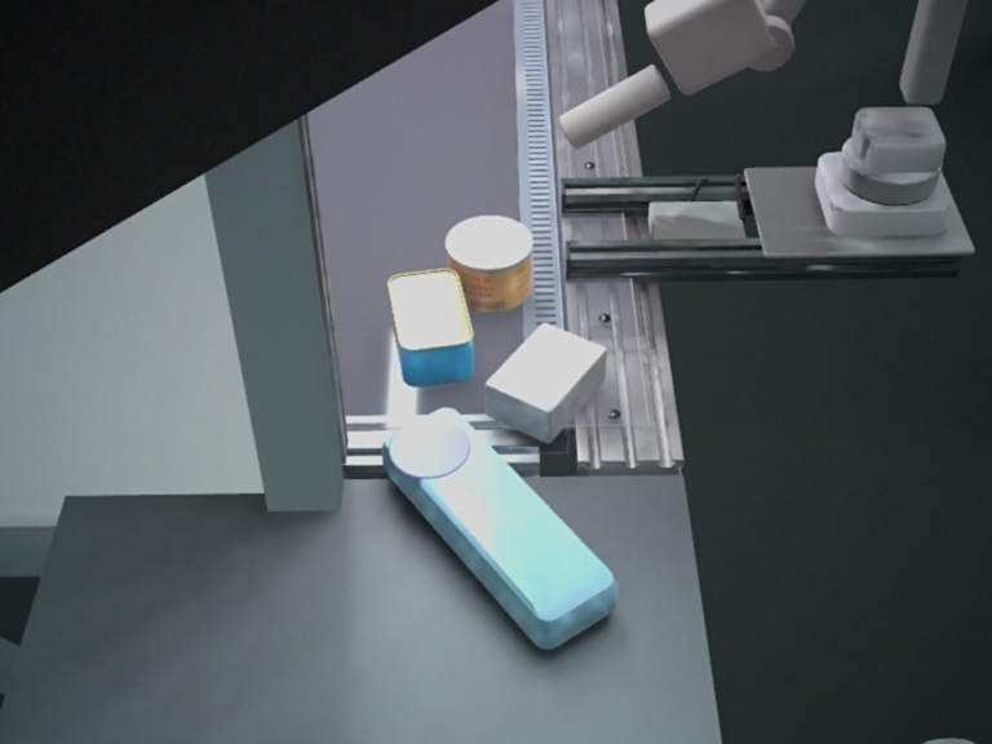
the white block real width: 0.3 feet
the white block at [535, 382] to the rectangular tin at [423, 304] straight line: 0.5 feet
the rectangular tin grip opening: 0.2 feet
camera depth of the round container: 4.2 feet
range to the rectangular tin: 4.0 feet
